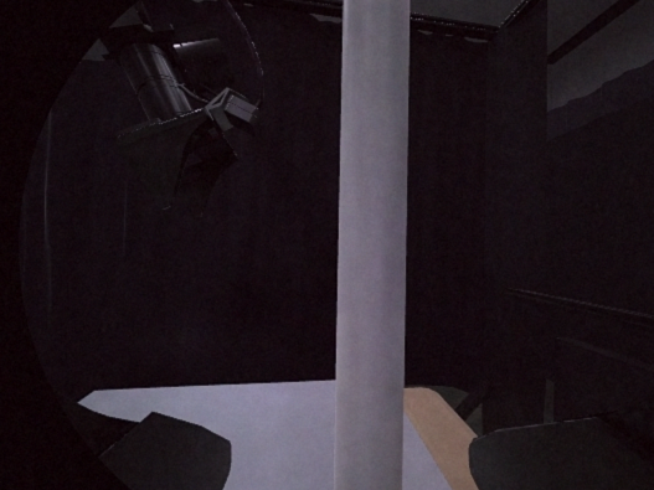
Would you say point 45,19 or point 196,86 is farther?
point 196,86

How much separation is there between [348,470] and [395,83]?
0.365 feet

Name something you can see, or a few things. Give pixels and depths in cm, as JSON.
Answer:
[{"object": "long cylindrical rod", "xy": [361, 243], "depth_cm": 6.9}]

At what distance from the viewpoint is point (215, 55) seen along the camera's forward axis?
33.5cm

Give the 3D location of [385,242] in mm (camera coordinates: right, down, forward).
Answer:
(17, -1, 68)

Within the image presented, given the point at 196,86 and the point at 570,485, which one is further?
the point at 196,86

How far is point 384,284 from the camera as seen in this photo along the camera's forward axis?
6.8 centimetres

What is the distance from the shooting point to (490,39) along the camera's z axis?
3.808 feet

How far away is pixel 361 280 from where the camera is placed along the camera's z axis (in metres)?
0.069

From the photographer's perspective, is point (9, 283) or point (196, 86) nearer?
point (9, 283)

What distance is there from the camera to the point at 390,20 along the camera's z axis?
0.226 feet

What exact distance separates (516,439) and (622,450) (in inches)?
1.13

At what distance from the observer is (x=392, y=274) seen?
6.9cm

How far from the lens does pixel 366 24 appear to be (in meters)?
0.070

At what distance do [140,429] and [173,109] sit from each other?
0.370 metres

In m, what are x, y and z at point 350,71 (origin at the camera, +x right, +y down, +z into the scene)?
(0.008, -0.052, 0.073)

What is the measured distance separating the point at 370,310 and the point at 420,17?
5.031 feet

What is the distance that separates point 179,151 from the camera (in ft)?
0.932
